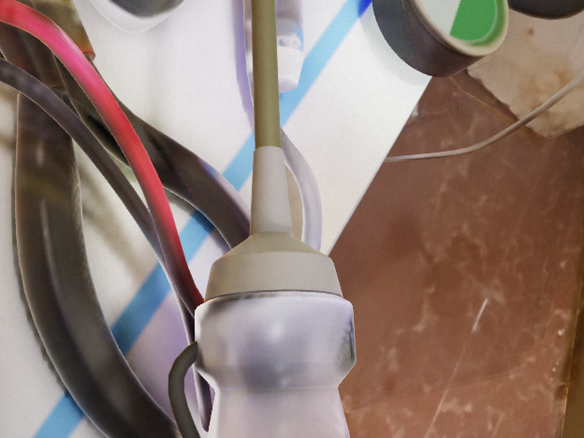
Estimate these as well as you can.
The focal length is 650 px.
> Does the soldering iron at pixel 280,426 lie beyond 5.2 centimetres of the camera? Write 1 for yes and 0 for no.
1
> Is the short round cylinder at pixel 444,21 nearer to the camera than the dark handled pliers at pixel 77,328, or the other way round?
the dark handled pliers
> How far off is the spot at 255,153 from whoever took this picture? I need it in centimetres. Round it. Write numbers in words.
twelve centimetres
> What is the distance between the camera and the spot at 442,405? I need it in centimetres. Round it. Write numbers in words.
one hundred twenty-one centimetres
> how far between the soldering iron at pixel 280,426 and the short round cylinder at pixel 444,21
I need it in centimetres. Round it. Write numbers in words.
seventeen centimetres
